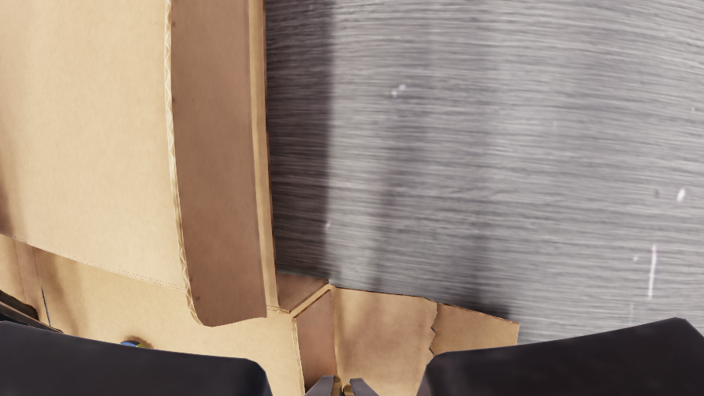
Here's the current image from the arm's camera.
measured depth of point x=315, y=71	126 mm
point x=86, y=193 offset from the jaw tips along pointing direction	29 mm
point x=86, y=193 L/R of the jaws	left
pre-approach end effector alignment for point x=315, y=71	left by 8 mm; up by 82 mm
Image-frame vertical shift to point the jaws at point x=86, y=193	up
